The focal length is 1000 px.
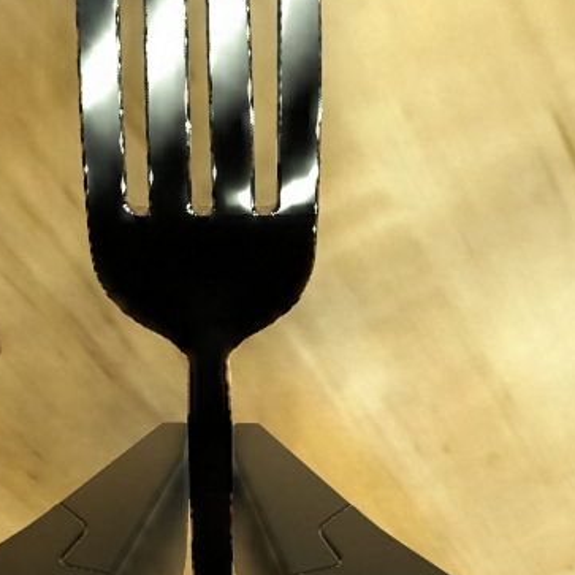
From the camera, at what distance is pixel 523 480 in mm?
189

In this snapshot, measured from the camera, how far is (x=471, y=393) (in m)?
0.17

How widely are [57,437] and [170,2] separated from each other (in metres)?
0.10

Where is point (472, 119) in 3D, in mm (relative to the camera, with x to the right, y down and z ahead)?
(26, -24, 143)

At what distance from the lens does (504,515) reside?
195mm

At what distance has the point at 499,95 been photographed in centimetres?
14.1

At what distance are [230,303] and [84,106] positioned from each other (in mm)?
29

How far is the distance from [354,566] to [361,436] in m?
0.09

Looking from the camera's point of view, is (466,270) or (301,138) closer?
(301,138)

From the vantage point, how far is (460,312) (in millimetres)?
164

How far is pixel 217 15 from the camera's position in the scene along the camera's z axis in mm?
96

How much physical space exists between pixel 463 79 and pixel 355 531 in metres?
0.07

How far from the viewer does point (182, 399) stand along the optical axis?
0.17 m

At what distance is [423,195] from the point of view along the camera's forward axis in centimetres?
15.0

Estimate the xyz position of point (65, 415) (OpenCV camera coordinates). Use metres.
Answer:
(-0.038, 0.022, 0.170)

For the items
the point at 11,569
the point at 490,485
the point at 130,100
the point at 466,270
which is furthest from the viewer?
the point at 490,485

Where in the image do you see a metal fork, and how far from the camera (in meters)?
(151, 257), 0.107 meters

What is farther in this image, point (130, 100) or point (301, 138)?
point (130, 100)
